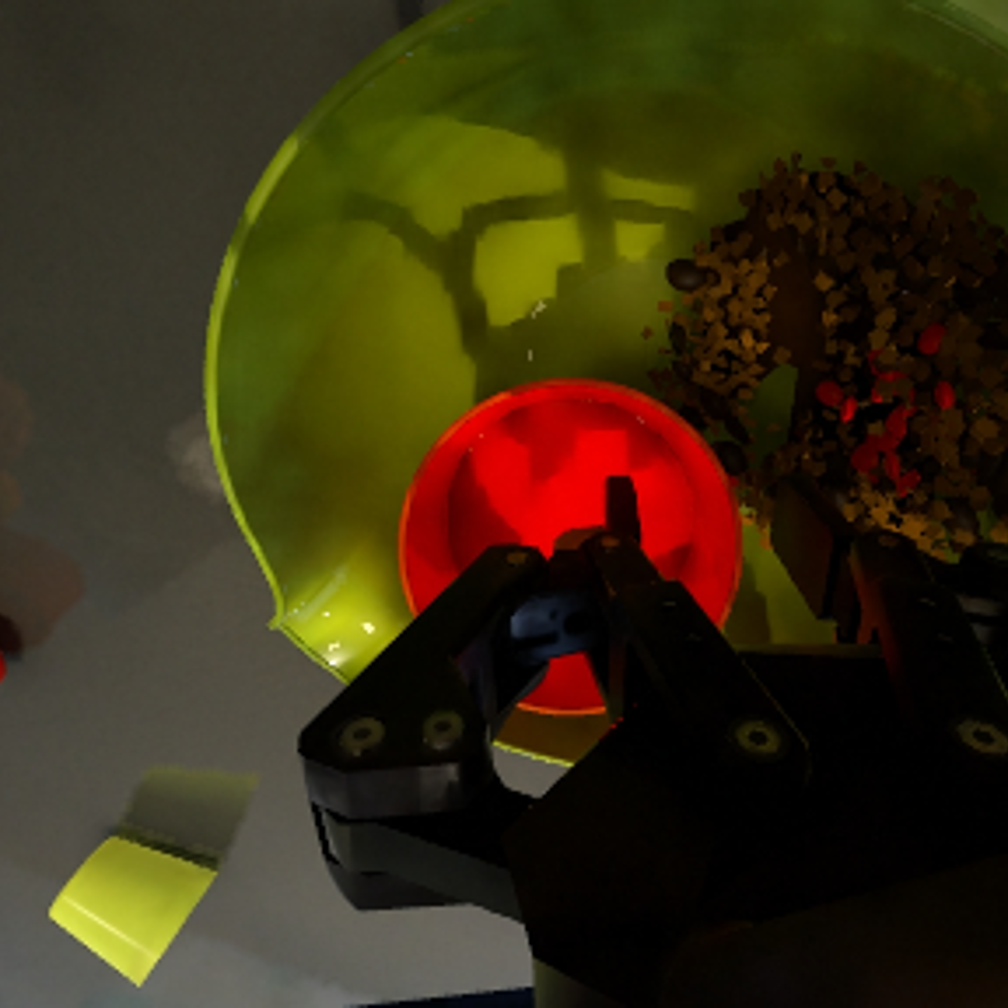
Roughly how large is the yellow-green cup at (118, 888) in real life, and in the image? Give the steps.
Physical size ≈ 8.2 cm
Edges: (83, 864), (177, 929)
Apparent size = √((177 - 83)² + (929 - 864)²) = 114 px
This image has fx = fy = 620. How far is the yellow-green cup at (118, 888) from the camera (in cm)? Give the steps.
Depth = focal length · physical size / apparent size = 620 · 8.2 / 114 = 44.6 cm
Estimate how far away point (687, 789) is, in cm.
7.2
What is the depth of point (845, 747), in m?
0.077
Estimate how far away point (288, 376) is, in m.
0.149
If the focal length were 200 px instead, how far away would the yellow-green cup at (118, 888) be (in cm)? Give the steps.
Depth = focal length · physical size / apparent size = 200 · 8.2 / 114 = 14.4 cm
